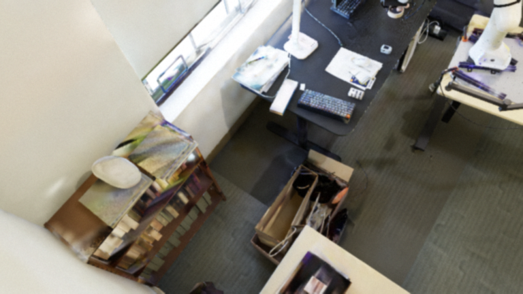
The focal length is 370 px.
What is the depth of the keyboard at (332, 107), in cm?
216.4
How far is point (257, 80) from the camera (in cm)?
226.7
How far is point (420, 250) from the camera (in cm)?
246.3
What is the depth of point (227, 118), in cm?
281.4
